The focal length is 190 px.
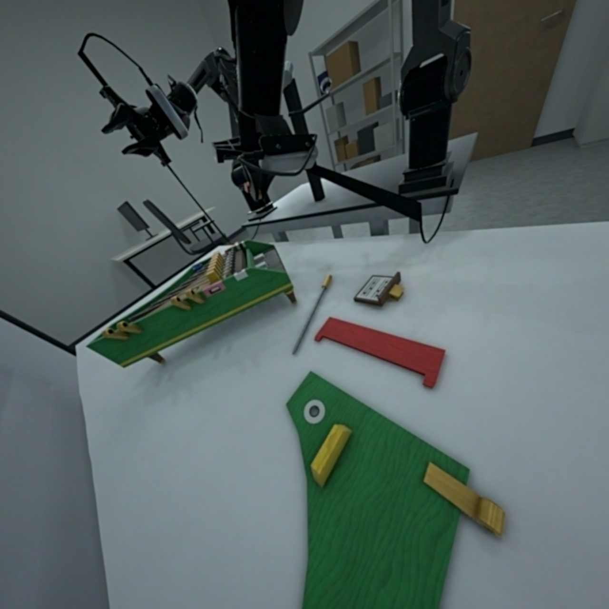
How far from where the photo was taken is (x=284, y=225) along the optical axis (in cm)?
70.1

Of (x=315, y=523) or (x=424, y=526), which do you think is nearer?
(x=424, y=526)

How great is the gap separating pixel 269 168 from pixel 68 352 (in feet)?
4.701

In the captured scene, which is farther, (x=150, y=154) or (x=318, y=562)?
(x=150, y=154)

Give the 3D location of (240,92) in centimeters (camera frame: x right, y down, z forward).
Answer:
(-8.2, -27.3, 24.7)

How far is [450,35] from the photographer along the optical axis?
284mm

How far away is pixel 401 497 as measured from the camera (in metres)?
0.156

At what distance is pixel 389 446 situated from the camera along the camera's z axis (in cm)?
18.2

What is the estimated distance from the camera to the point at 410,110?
374 mm

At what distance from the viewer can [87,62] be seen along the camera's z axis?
0.378 m

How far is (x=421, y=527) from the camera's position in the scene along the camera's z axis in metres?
0.142

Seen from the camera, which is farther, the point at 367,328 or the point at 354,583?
the point at 367,328

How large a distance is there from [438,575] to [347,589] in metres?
0.063

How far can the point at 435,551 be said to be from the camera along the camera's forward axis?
0.133 metres

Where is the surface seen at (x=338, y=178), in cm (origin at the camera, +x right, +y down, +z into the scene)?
(5.6, -20.6, 31.2)

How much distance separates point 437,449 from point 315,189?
70.4cm

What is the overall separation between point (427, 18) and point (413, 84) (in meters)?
0.067
